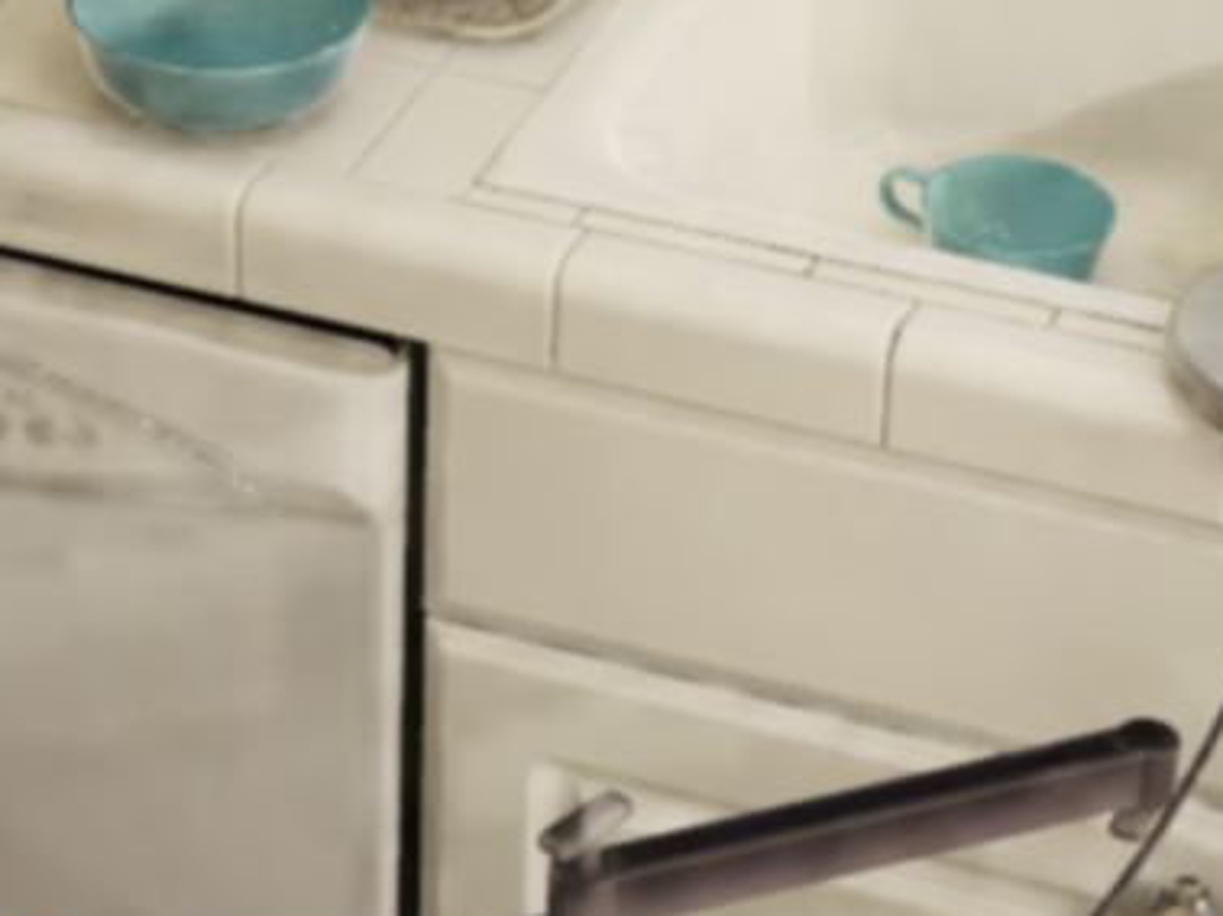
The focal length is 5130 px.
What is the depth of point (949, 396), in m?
2.254
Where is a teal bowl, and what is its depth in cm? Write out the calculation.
Position in the image: (266, 11)
Endpoints: (77, 32), (361, 32)
Span in pixels = 361 − 77 = 284 px
True span ≈ 13.3 cm
Distance = focal length × true span ÷ span in pixels = 5130 × 13.3 ÷ 284 = 240.2 cm
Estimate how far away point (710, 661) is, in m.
2.393
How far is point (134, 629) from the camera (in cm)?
251.8
